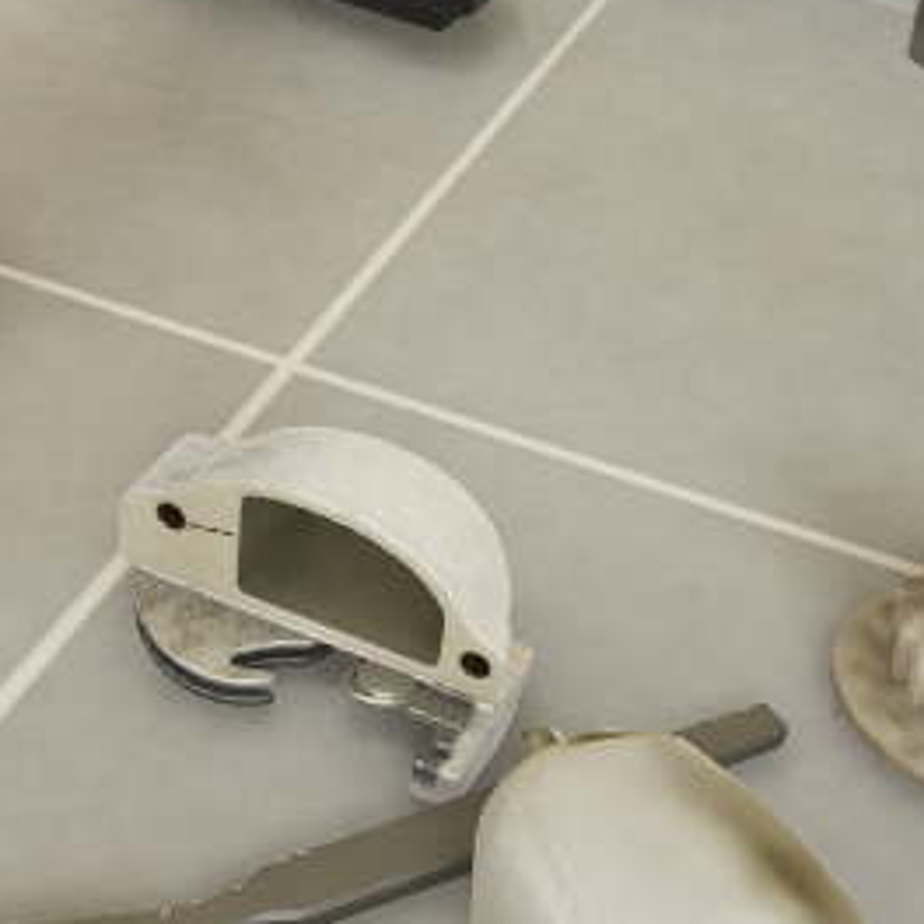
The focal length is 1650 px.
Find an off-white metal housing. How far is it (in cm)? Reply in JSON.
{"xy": [365, 572], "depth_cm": 36.9}
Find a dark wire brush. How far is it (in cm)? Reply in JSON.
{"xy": [278, 897], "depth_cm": 31.4}
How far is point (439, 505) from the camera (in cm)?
34.5
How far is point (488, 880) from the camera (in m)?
0.296
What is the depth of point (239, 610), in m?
0.363
